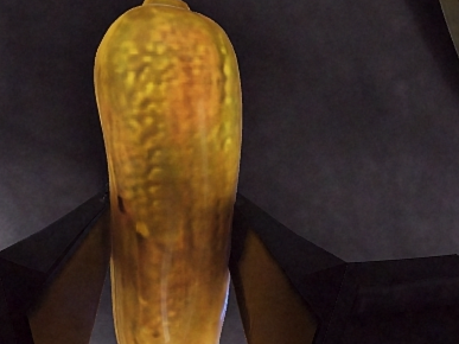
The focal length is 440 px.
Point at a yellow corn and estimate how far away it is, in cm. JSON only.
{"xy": [191, 131], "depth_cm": 10.5}
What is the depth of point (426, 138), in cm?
14.9
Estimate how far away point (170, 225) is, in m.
0.108
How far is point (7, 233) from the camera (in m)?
0.153
